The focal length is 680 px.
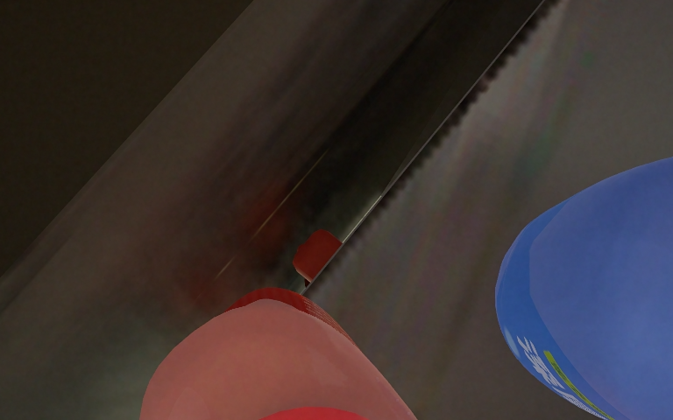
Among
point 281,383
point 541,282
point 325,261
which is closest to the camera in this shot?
point 281,383

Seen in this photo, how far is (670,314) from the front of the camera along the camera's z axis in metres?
0.170

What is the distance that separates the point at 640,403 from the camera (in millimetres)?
186

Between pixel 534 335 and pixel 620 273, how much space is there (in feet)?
0.196

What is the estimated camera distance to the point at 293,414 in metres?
0.093

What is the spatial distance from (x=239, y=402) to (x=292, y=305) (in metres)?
0.086

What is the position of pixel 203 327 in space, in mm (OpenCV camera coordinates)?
(-22, 20, 115)

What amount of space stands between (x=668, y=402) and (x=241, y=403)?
0.132m

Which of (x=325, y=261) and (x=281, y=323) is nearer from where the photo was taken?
(x=281, y=323)

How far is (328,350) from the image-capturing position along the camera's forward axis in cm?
10.8

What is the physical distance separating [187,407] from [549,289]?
0.456 feet

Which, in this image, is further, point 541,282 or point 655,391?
point 541,282

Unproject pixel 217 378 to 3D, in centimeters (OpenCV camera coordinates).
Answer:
(-1.8, 2.5, 10.3)

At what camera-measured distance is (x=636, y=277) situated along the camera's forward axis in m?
0.176

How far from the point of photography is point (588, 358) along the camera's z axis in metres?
0.193

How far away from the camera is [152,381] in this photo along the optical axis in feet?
0.366

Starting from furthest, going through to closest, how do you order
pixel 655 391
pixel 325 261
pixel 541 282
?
pixel 325 261
pixel 541 282
pixel 655 391

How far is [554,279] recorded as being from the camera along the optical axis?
0.208m

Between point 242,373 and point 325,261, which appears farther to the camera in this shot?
point 325,261

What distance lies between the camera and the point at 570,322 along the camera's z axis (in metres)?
0.197

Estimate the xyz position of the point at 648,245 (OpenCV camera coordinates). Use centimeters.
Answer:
(8.0, 0.9, 17.5)
